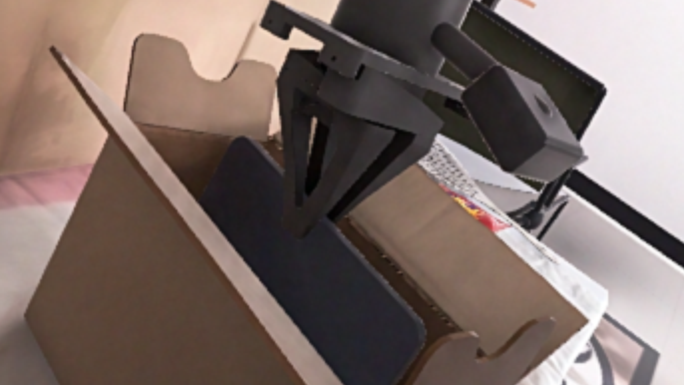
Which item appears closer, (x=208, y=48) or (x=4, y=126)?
(x=4, y=126)

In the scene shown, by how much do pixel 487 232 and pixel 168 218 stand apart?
161 millimetres

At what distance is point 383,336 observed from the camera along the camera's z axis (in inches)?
12.78

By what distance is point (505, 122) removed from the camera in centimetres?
27.5

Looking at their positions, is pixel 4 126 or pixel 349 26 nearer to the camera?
pixel 349 26

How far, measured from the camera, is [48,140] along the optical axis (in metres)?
0.55

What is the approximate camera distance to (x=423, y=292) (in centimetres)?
36.6

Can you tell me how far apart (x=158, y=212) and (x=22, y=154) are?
23.7 centimetres

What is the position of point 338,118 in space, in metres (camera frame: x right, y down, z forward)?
(-0.001, -0.033, 0.325)

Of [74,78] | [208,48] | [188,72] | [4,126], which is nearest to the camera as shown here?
[74,78]

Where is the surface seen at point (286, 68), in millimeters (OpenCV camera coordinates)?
(-26, -59, 350)

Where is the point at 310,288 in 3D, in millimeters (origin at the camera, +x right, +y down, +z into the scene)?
(-15, 47, 357)

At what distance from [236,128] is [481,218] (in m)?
0.49

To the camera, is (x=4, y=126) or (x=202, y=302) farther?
(x=4, y=126)

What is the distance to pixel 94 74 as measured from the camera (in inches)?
21.45

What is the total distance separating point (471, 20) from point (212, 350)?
4.530 feet

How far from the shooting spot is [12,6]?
1.494ft

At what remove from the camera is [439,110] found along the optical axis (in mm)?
1768

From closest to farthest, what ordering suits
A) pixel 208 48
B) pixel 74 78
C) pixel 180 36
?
pixel 74 78
pixel 180 36
pixel 208 48

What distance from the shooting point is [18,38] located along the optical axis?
1.552 feet

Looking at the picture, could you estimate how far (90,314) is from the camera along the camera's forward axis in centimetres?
37.9

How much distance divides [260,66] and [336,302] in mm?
160
